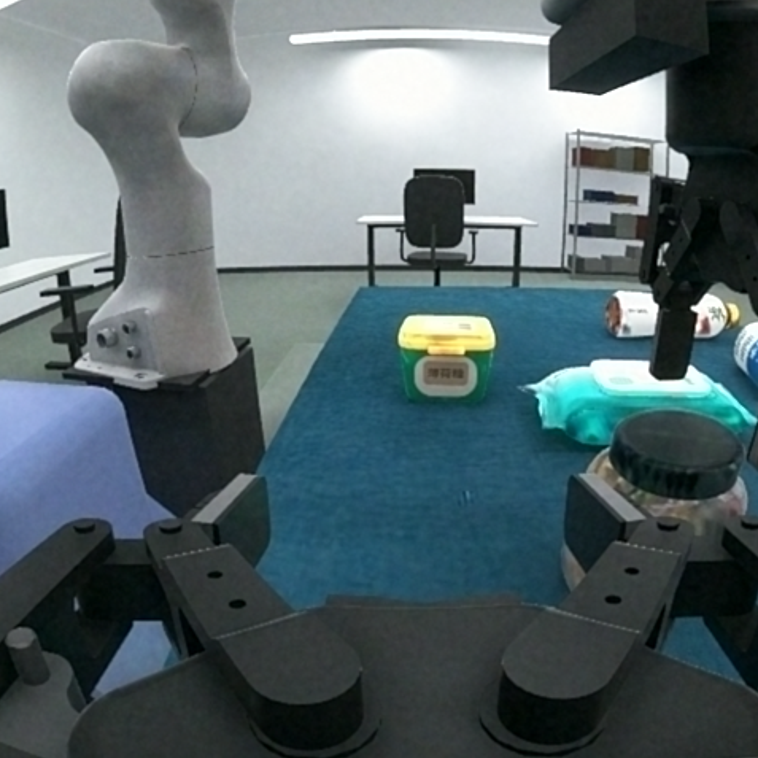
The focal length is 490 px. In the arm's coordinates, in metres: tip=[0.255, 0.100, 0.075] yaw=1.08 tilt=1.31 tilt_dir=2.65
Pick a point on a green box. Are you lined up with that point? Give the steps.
Green box: pixel (453, 345)
Where the gripper would land, going straight down: (414, 701)
Offset right in the picture: about 0.038 m
Offset up in the picture: about 0.303 m
Picture right, in the arm's axes = (cos(yaw), sin(yaw)) = (cos(1.08), sin(1.08)) = (0.471, 0.882)
Picture up, in the arm's axes = (-sin(yaw), cos(yaw)) = (-0.882, 0.471)
Move = offset right * picture right + offset up * picture up = 0.038 * (0.471, 0.882) + 0.303 * (-0.882, 0.471) = (-0.249, 0.176) m
New position = tip + move = (0.255, 0.100) + (-0.249, 0.176) = (0.006, 0.276) m
Length of the move = sqrt((-0.249)^2 + 0.176^2) = 0.305 m
Lined up (within 0.02 m)? 0.305 >= 0.02, so no
